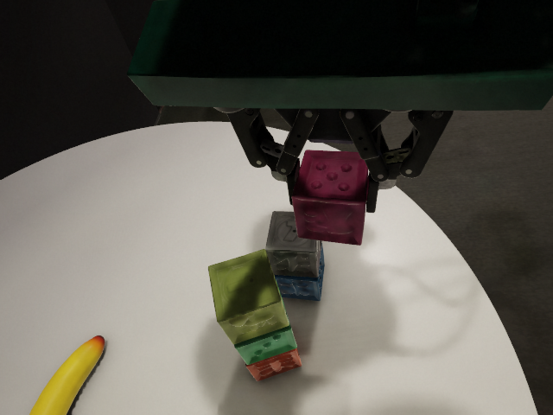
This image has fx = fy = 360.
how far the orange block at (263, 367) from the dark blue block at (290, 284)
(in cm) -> 9.8 centimetres
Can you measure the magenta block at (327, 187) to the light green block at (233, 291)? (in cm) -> 11.6 centimetres
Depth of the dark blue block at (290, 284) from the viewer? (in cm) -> 42.9 centimetres
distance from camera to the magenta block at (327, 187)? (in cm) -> 27.1 centimetres
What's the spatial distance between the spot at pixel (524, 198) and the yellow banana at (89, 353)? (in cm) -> 151.9 centimetres
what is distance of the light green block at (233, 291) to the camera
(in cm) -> 29.5 centimetres
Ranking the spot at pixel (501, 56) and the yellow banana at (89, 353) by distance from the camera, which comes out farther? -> The yellow banana at (89, 353)
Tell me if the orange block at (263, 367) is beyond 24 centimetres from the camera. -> Yes
